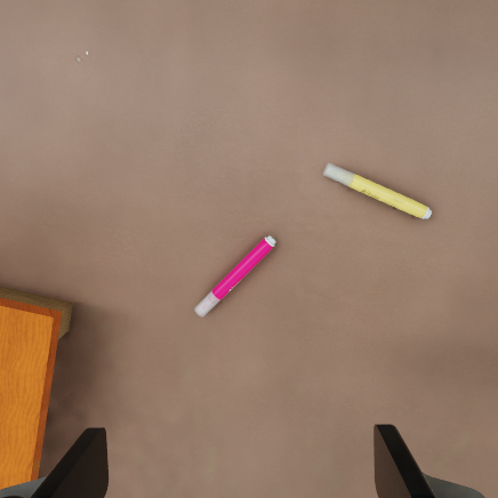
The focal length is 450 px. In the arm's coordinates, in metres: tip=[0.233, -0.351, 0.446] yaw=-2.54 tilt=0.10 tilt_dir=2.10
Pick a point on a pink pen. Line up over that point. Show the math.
Pink pen: pixel (254, 254)
Where the gripper would land: (261, 234)
Offset right in the image ≈ -0.009 m
Offset up in the image ≈ -0.020 m
Image right, in the arm's axes = (cos(yaw), sin(yaw)) = (cos(-2.54), sin(-2.54)) = (-0.824, -0.566)
Image up, in the arm's axes = (-sin(yaw), cos(yaw)) = (0.566, -0.824)
Move = offset right × image right + offset up × image up = -0.009 × (-0.824, -0.566) + (-0.020) × (0.566, -0.824) = (-0.004, 0.022) m
Target = tip + move = (0.233, -0.351) + (-0.004, 0.022) = (0.229, -0.329) m
Length of the move = √((-0.004)² + 0.022²) = 0.022 m
Lined up before moving (within 0.02 m)? 0.022 ≥ 0.02, so no
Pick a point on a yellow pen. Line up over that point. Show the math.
Yellow pen: pixel (415, 207)
Where the gripper would land: (261, 234)
Offset right in the image ≈ 0.181 m
Offset up in the image ≈ 0.031 m
Image right, in the arm's axes = (cos(yaw), sin(yaw)) = (cos(-2.54), sin(-2.54)) = (-0.824, -0.566)
Image up, in the arm's axes = (-sin(yaw), cos(yaw)) = (0.566, -0.824)
Move = offset right × image right + offset up × image up = 0.181 × (-0.824, -0.566) + 0.031 × (0.566, -0.824) = (-0.132, -0.128) m
Target = tip + move = (0.233, -0.351) + (-0.132, -0.128) = (0.101, -0.479) m
Length of the move = √((-0.132)² + (-0.128)²) = 0.184 m
Lined up before moving (within 0.02 m)? 0.184 ≥ 0.02, so no
